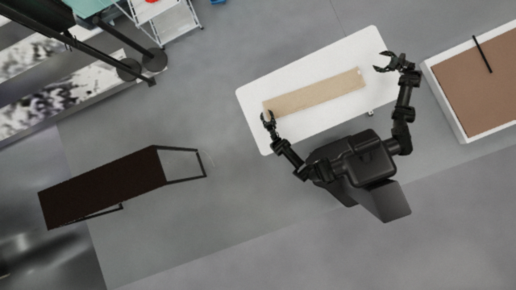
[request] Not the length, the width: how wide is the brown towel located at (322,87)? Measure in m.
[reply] 0.17
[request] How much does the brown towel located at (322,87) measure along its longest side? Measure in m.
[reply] 0.78
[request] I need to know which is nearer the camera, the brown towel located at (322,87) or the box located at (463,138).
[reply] brown towel
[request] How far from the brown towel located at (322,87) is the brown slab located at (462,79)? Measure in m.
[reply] 1.50
